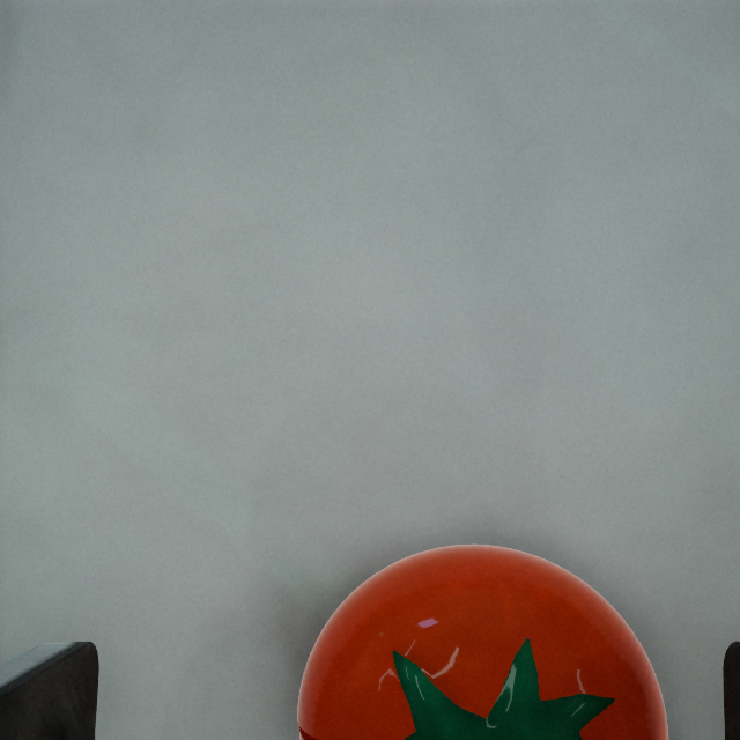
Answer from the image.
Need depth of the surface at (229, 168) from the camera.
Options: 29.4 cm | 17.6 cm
17.6 cm
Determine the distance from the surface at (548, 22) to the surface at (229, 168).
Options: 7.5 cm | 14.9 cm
7.5 cm
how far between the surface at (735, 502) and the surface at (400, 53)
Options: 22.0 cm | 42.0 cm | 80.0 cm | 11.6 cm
11.6 cm
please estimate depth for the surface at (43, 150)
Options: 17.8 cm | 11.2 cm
17.8 cm
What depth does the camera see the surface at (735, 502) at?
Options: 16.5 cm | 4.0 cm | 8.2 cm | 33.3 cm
16.5 cm
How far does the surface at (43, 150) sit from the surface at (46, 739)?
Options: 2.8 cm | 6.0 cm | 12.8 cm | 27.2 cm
12.8 cm
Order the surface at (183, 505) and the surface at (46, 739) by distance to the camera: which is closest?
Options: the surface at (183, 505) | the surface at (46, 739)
the surface at (46, 739)
